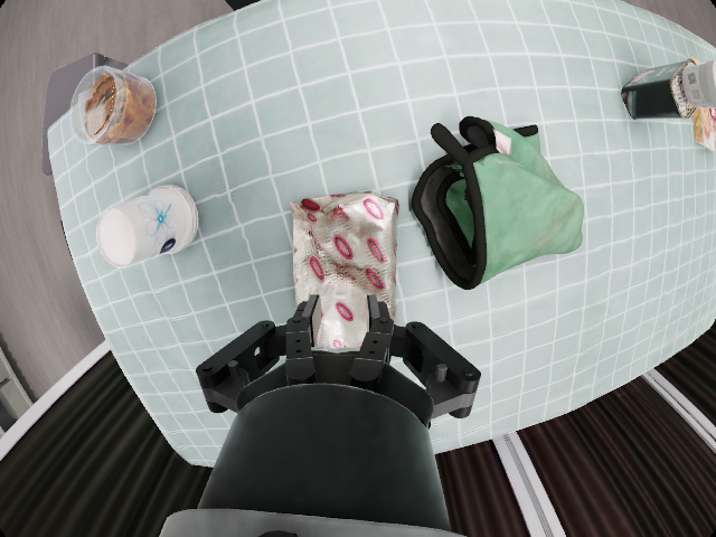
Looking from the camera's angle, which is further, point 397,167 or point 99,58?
point 99,58

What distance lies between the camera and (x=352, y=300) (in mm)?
292

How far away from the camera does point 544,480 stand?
1.245 ft

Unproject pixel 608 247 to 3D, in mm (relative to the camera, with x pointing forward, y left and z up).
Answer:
(299, -320, 26)

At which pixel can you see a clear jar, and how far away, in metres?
[129, 130], 0.226 metres

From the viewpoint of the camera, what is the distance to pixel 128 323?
33.4cm

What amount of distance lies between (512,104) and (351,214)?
20.2cm

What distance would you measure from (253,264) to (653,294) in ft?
1.907

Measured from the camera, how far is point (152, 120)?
253 mm

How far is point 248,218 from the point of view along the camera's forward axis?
29.2 cm

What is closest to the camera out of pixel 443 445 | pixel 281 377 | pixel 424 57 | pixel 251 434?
pixel 251 434

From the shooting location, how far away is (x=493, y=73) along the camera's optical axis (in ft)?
0.788

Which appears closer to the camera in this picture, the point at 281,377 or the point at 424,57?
the point at 281,377

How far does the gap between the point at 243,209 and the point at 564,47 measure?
39.9cm

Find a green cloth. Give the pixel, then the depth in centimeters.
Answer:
(498, 218), 21.5 centimeters

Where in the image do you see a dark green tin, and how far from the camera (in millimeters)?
[657, 101], 183 millimeters

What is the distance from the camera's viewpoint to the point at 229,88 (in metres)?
0.246

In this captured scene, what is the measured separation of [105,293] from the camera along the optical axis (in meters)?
0.320

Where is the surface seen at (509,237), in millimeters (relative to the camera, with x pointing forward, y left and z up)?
(222, -121, 24)

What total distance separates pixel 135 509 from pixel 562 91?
0.915m
